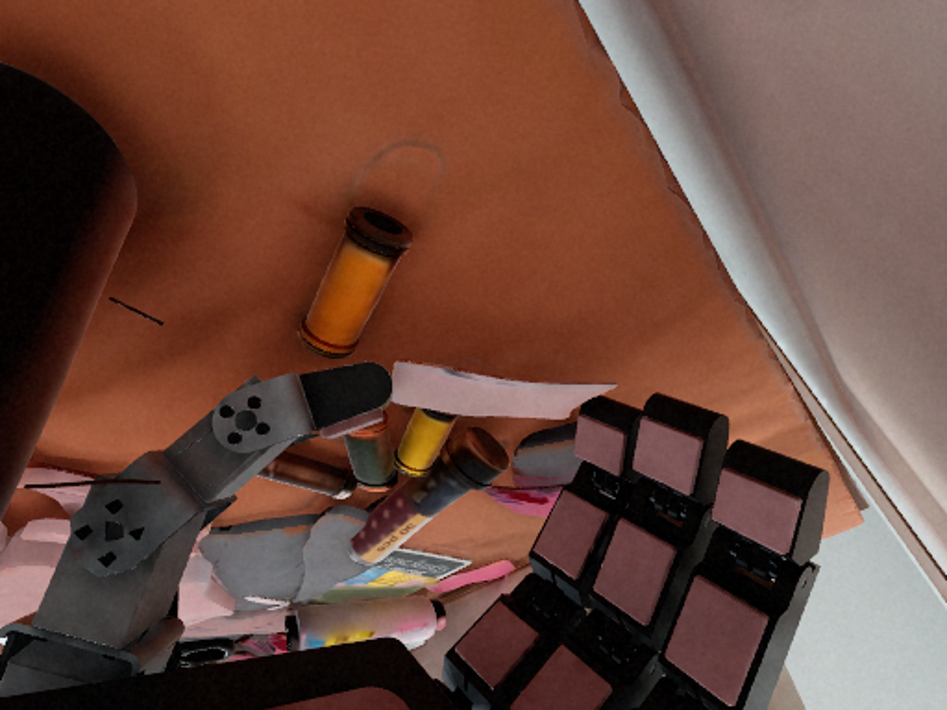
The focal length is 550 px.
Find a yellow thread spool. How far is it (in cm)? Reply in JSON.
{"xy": [420, 437], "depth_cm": 25.5}
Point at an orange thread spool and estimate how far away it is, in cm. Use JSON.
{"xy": [343, 283], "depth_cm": 17.7}
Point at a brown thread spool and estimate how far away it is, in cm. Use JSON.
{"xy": [298, 474], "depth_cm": 26.0}
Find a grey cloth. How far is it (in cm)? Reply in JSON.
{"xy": [285, 564], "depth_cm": 33.9}
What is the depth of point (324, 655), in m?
0.18
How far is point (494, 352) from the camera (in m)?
0.24
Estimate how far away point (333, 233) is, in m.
0.18
